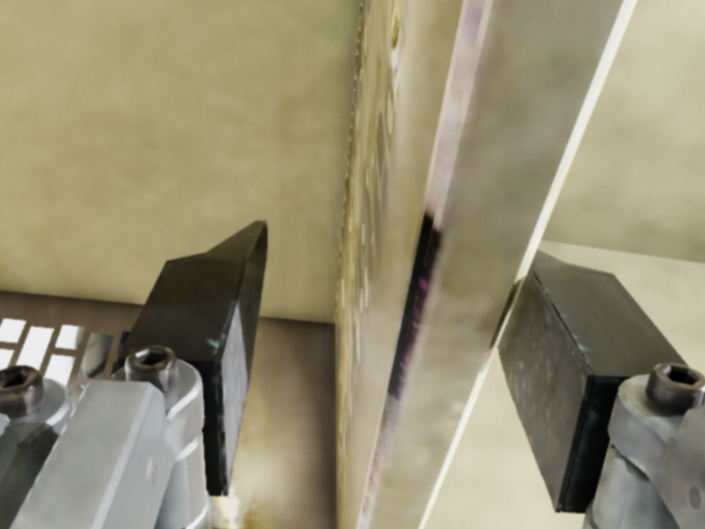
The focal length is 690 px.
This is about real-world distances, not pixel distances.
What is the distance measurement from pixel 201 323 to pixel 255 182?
0.198 metres

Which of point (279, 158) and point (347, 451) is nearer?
point (347, 451)

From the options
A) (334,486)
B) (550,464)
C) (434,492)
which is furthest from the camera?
(334,486)

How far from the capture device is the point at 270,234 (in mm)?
300

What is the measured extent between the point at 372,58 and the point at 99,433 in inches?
5.85

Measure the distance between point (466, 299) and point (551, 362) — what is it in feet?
0.056

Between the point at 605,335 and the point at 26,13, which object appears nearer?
the point at 605,335

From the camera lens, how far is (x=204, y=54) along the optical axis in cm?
23.3

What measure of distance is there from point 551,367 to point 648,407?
1.9 centimetres

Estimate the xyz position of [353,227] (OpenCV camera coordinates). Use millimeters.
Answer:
(0, -13, 236)

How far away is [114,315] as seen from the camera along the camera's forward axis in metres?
0.342

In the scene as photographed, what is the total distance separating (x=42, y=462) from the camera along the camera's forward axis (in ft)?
0.208

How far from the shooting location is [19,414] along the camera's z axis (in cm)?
6.3

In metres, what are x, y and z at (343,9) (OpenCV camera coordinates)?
(-0.003, -0.080, 0.218)

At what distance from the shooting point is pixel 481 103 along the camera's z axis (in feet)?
0.254

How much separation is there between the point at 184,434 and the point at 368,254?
116mm

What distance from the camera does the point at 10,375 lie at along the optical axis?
0.065m

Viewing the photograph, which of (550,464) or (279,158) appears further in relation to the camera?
(279,158)

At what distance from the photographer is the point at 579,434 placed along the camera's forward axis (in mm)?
82

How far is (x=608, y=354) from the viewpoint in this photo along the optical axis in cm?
8.2

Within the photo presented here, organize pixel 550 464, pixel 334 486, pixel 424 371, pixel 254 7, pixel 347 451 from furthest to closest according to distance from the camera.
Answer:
1. pixel 334 486
2. pixel 347 451
3. pixel 254 7
4. pixel 424 371
5. pixel 550 464

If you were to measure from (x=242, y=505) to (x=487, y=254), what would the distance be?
0.234 meters

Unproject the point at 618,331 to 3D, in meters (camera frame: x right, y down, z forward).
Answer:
(0.032, 0.008, 0.087)
